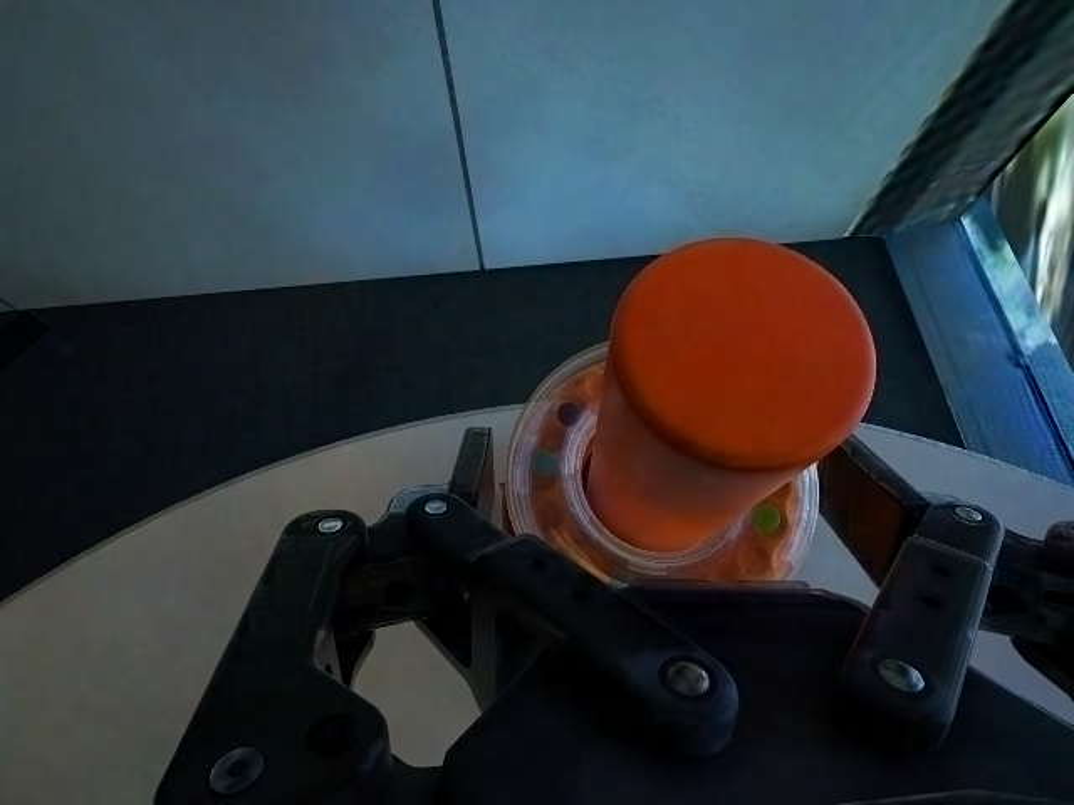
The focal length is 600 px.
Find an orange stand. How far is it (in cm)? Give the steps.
Location: (737, 374)
Edge pixels: (634, 280), (780, 486)
Apparent size = sqrt((780 - 634)**2 + (486 - 280)**2) = 252 px
Actual size ~ 3.9 cm
Distance = focal length * actual size / apparent size = 600 * 3.9 / 252 = 9.3 cm
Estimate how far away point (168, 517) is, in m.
0.28
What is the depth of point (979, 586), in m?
0.09
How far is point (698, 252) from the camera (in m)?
0.10
